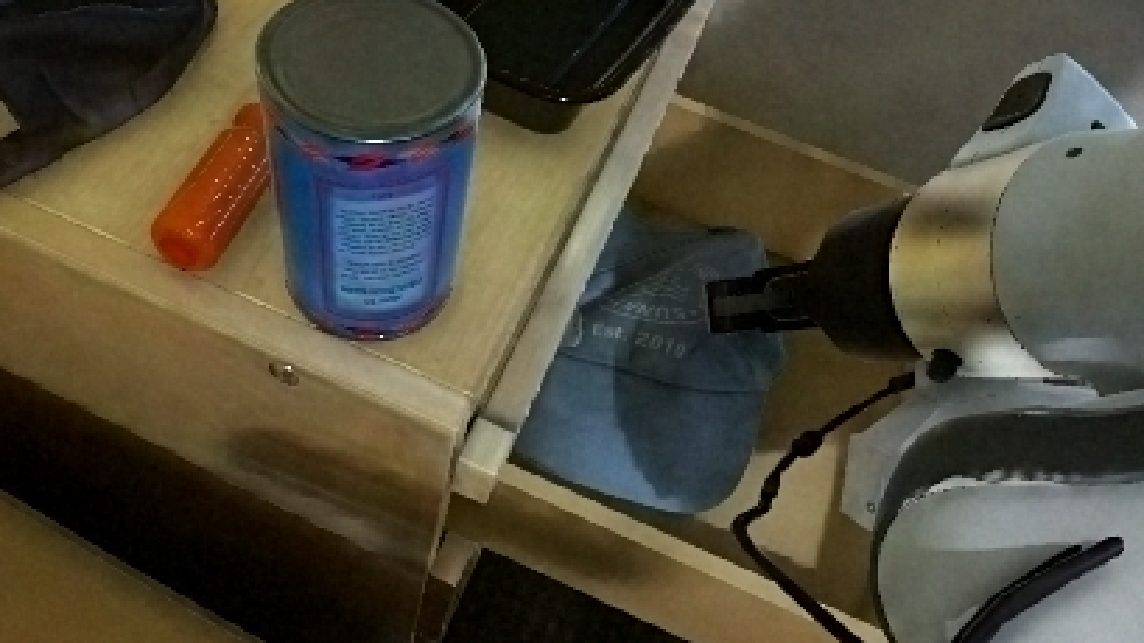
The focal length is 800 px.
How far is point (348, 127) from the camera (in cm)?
24.2
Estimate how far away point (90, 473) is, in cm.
65.5
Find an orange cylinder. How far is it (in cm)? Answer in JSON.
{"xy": [191, 239], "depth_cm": 31.9}
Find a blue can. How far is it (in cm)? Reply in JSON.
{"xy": [392, 132], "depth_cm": 24.1}
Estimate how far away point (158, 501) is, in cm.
63.6
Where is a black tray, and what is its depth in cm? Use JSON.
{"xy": [546, 15], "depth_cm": 45.1}
